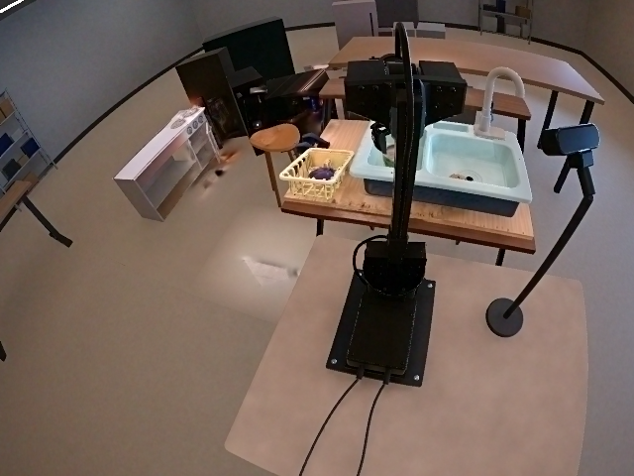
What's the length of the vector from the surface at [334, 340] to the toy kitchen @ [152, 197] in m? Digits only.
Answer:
2.006
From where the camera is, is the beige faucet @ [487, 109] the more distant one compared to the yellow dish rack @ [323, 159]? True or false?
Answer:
False.
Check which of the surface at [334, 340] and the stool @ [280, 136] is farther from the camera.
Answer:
stool @ [280, 136]
